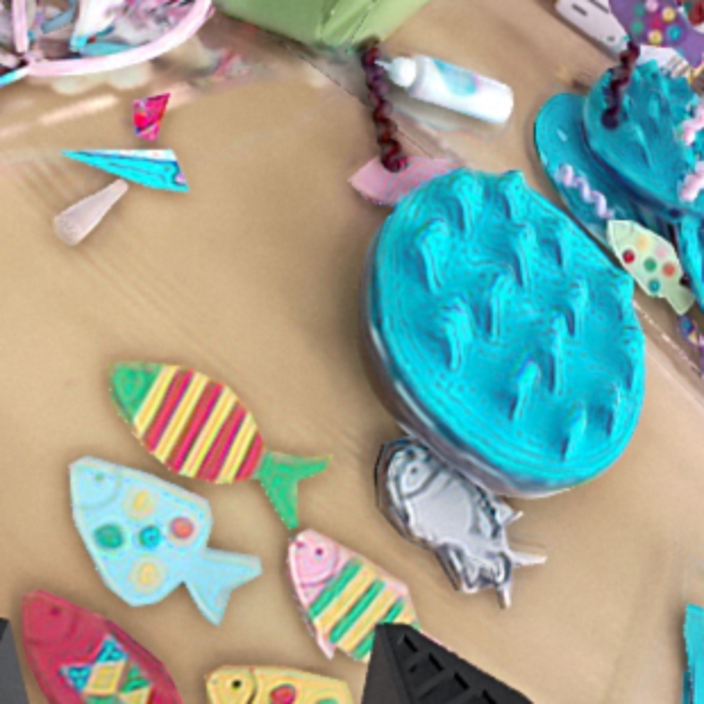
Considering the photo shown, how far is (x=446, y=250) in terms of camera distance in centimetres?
27.3

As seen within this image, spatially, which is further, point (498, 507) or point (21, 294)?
point (498, 507)

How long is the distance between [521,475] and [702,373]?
19.1 cm

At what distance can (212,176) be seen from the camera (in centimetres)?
27.6

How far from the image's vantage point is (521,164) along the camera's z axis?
377mm

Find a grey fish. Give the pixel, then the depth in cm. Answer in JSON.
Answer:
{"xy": [418, 478], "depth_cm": 25.3}

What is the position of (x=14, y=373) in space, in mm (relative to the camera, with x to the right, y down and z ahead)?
(-112, 10, 205)

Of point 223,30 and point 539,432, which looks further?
point 223,30

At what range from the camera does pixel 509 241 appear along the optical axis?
0.289m

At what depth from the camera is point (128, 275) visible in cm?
23.9

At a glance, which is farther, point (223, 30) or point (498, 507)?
point (223, 30)

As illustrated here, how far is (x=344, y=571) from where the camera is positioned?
0.748 feet

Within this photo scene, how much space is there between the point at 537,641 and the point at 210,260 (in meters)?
0.205

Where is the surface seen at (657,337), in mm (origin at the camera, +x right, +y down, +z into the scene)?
(179, -3, 367)

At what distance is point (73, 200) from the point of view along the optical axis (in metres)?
0.241

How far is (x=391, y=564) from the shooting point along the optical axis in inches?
9.47

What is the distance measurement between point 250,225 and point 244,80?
0.089m

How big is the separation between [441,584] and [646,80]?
0.378 m
